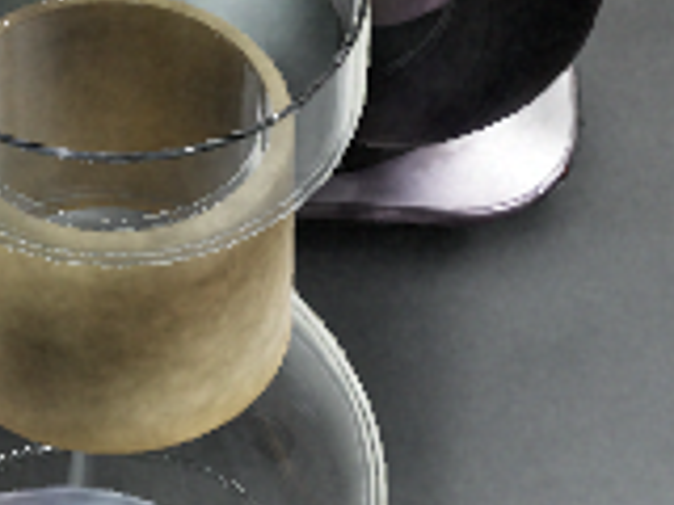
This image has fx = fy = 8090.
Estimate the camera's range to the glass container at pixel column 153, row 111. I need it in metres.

1.85

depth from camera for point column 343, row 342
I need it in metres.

1.99

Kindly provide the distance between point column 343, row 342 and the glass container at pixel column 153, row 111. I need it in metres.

0.15

